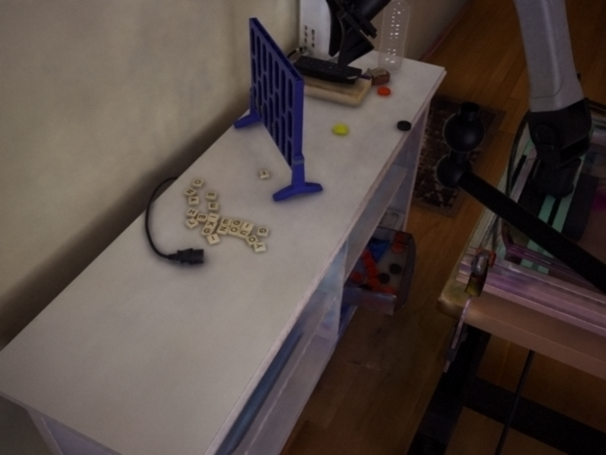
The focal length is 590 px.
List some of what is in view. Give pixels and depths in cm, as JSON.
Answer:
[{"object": "black power cable", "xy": [189, 258], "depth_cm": 99.9}, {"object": "clear plastic bottle", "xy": [389, 61], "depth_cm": 148.9}, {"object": "black remote control", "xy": [350, 77], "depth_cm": 139.1}]

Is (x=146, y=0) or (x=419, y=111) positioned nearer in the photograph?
(x=146, y=0)

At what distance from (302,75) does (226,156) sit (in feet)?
1.107

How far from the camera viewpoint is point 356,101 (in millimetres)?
1384

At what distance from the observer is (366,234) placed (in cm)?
152.1

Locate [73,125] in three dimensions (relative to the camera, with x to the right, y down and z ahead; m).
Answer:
(-0.381, -0.169, 0.981)

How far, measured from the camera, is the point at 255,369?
0.867 metres

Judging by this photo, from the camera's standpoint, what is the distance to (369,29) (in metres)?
1.106

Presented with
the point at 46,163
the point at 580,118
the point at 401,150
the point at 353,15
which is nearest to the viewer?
the point at 580,118

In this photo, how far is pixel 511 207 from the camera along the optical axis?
43.4cm

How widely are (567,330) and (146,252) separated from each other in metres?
0.679

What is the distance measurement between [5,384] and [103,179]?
40.7 cm

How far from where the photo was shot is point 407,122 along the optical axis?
134.1 cm

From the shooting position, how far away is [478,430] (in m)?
1.475

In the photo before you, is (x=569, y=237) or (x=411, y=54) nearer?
(x=569, y=237)

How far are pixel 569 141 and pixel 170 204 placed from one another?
0.700 m

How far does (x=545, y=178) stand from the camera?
94.0cm

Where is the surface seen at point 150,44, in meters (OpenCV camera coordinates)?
(-0.280, -0.334, 1.083)
